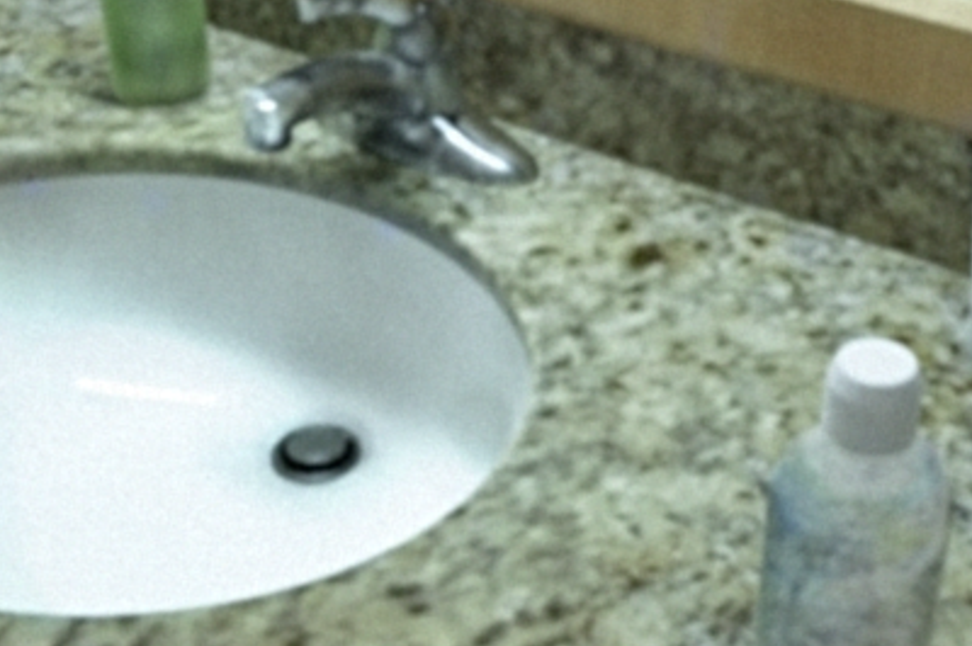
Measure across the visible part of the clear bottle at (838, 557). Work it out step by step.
Physical size ≈ 5.9 cm
Endpoints: (763, 545), (942, 575)
Size in pixels = √((942 − 763)² + (575 − 545)²) = 181 px
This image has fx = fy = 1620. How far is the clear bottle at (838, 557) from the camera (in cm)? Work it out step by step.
Depth = focal length × physical size ÷ size in pixels = 1620 × 5.9 ÷ 181 = 52.8 cm
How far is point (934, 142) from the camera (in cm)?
82.3
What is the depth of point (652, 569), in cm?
65.1
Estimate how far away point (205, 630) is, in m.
0.61
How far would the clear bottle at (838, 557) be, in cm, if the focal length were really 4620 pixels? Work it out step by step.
Depth = focal length × physical size ÷ size in pixels = 4620 × 5.9 ÷ 181 = 150.6 cm
